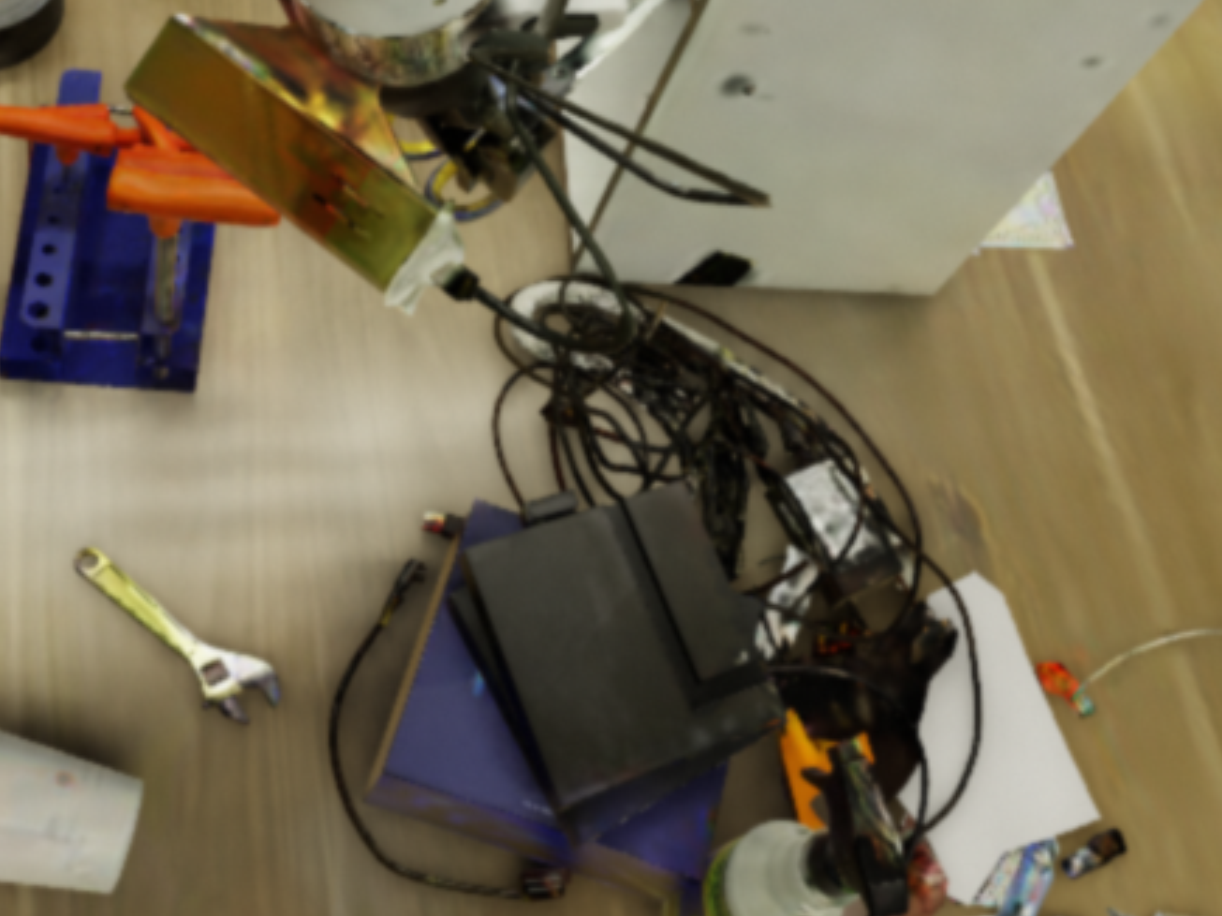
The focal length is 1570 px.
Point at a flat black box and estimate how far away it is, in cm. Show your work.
Location: (661, 633)
Edges: (570, 514), (671, 767)
Size in the image = sqrt((671 - 570)^2 + (767 - 514)^2) = 272 px
Physical size ≈ 15.4 cm
Depth = focal length * physical size / size in the image = 1570 * 15.4 / 272 = 88.9 cm
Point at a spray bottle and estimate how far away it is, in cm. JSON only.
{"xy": [759, 880], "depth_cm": 83.5}
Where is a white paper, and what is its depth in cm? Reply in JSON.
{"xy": [1015, 768], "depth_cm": 105.0}
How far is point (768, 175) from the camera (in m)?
1.05
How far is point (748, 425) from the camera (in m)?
1.12
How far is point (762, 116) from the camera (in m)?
0.99
